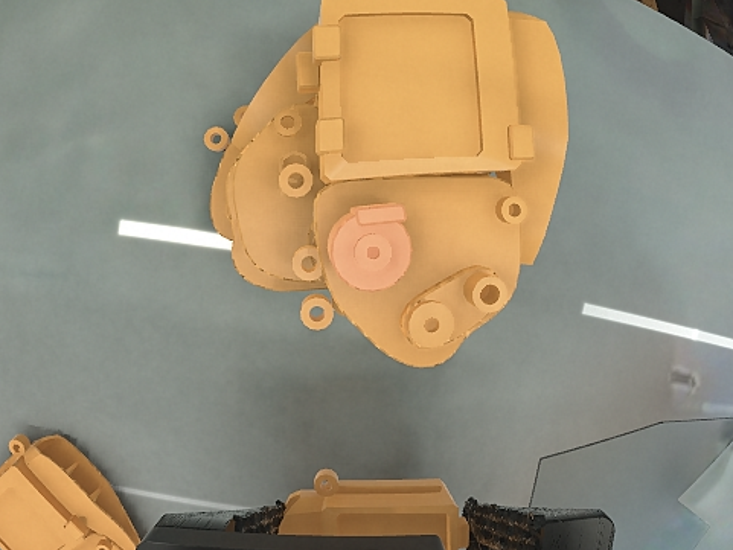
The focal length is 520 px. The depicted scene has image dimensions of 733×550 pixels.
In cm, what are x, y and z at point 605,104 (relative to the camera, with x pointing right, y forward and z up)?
(10.8, 21.2, 8.0)

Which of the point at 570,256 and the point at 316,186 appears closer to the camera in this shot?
the point at 316,186

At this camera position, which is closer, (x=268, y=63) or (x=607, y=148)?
(x=268, y=63)

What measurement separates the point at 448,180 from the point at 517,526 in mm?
94

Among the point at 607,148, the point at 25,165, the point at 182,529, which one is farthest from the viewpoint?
the point at 607,148

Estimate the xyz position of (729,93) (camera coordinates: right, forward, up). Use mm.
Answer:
(193, 221, 103)

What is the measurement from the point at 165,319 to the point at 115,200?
2.09 inches

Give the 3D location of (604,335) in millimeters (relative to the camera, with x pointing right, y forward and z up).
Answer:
(114, 228, -27)

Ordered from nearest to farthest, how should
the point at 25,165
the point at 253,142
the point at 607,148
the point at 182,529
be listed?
1. the point at 182,529
2. the point at 253,142
3. the point at 25,165
4. the point at 607,148

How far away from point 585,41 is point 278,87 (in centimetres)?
14.9

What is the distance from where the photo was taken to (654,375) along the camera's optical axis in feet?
0.776

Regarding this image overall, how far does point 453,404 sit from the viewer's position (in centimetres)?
22.2

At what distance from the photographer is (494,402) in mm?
225

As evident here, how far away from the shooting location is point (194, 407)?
207 mm

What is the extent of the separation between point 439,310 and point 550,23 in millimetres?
157

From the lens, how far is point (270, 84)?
145mm

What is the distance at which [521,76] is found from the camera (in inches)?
4.93

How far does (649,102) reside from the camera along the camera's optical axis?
21.5cm

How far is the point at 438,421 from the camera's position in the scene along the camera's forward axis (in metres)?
0.223

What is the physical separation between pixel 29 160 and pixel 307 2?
0.131 meters

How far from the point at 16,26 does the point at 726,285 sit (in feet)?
1.208

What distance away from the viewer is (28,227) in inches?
7.33
